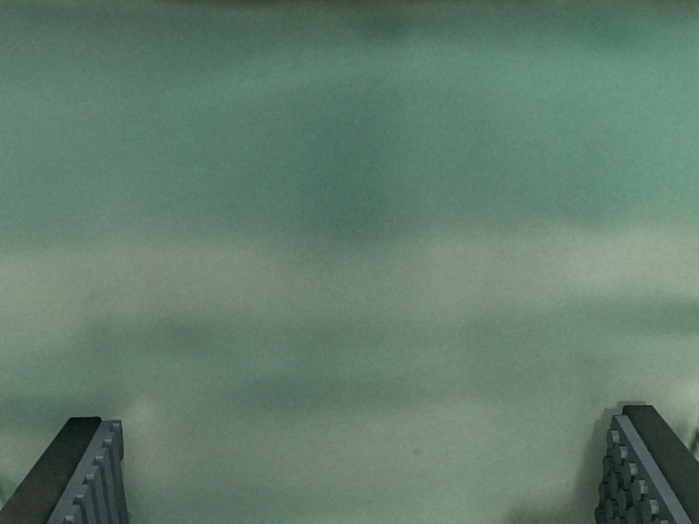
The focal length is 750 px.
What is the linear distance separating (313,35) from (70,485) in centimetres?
7.3

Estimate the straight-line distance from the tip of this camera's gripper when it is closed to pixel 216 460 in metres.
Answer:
0.029

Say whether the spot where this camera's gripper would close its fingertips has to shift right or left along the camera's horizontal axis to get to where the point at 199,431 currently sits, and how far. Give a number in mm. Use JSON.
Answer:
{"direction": "left", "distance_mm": 26}

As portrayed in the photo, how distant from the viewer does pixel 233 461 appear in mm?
118

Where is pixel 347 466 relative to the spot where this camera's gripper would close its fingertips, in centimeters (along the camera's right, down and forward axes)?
(-0.3, 0.1, -2.0)

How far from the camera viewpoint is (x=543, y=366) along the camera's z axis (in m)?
0.120

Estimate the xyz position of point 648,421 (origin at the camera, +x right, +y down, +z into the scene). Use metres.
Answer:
(0.047, 0.025, 0.118)

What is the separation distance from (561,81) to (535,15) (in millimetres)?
11

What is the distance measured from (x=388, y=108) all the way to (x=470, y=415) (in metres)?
0.049

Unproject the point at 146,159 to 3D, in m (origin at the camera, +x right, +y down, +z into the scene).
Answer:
(-0.029, -0.015, 0.108)

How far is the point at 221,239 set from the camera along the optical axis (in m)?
0.111

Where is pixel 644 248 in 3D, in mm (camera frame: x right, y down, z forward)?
(45, -2, 115)

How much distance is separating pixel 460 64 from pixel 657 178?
0.111ft

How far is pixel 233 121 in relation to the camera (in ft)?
0.343

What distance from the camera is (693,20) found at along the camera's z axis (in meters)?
0.108

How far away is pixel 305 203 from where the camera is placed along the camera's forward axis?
11.0 centimetres

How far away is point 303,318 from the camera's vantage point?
0.113 meters

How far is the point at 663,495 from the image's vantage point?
4.06 inches

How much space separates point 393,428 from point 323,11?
63mm

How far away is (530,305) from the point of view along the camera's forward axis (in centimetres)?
11.4

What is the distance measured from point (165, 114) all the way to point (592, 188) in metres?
0.063
